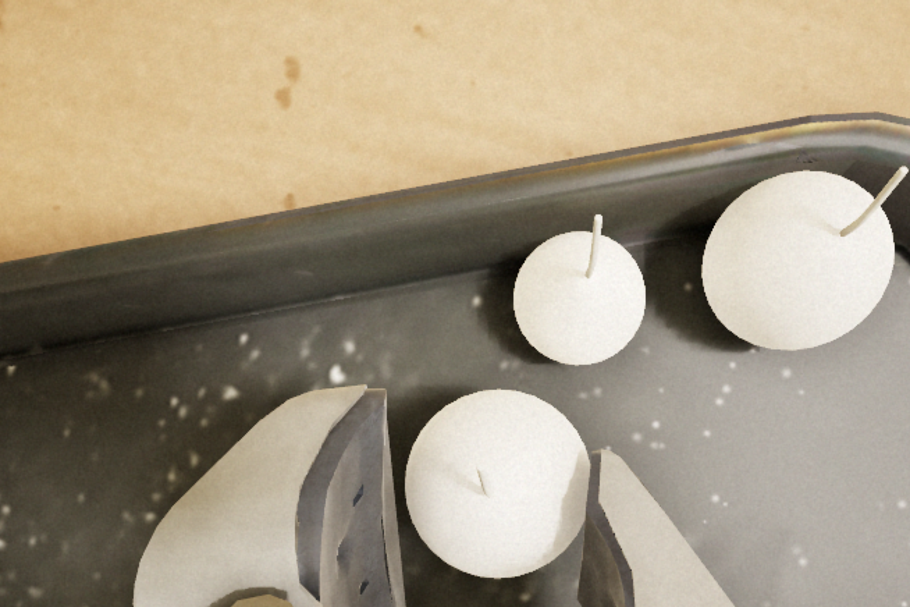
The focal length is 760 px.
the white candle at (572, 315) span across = 2.4 cm.
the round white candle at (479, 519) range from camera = 10.9 cm.
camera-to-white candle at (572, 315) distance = 12.6 cm.
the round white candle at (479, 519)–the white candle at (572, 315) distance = 3.8 cm.
